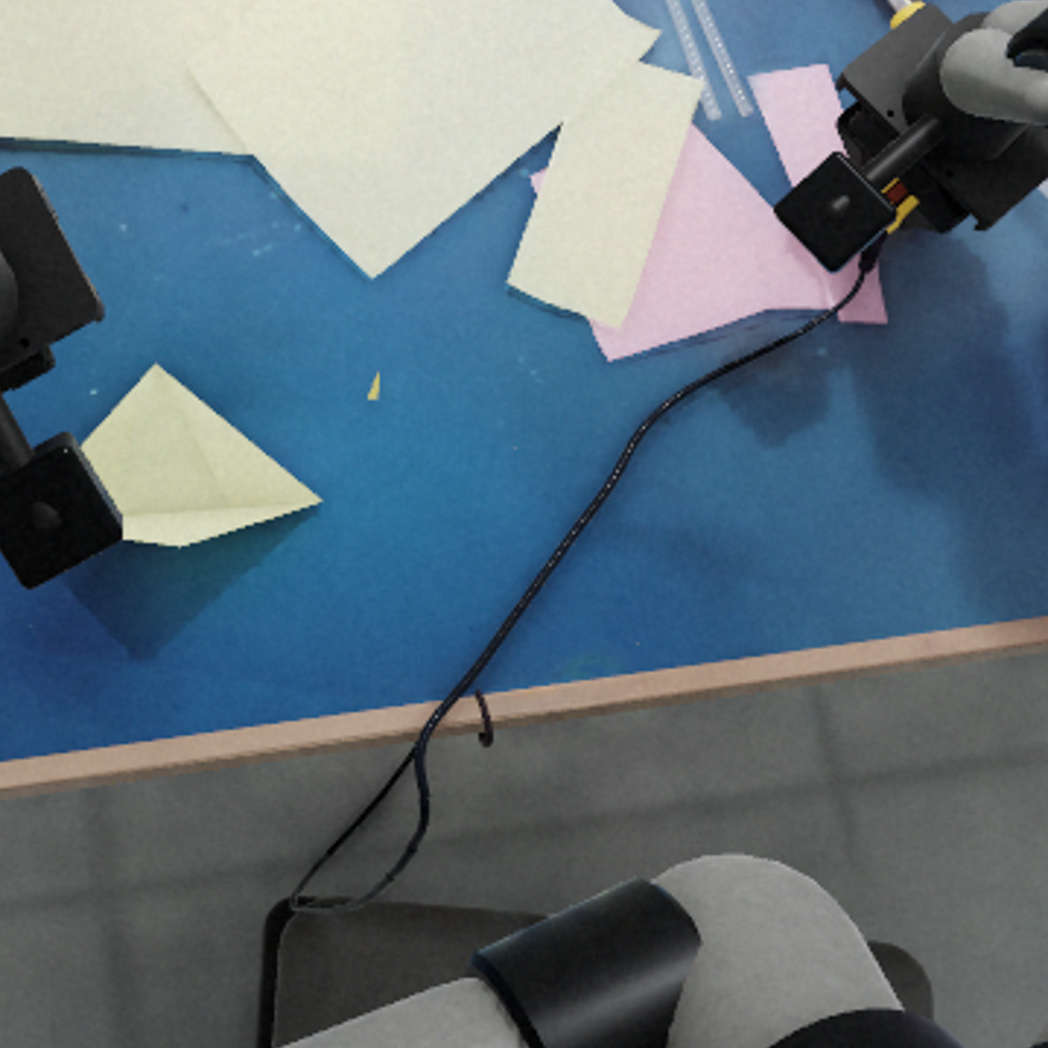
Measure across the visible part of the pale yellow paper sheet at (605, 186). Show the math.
Physical span ≈ 6.1 cm
Endpoints: (548, 167), (662, 205)
Apparent span = √((662 - 548)² + (205 - 167)²) = 120 px
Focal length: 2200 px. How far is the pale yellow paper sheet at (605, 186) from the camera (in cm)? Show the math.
Depth = focal length × physical span / apparent span = 2200 × 6.1 / 120 = 111.8 cm
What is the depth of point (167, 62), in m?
1.132
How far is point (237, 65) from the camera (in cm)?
113.2
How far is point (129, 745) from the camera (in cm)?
101.4
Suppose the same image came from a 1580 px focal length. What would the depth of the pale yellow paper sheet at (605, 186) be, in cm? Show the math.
Depth = focal length × physical span / apparent span = 1580 × 6.1 / 120 = 80.3 cm
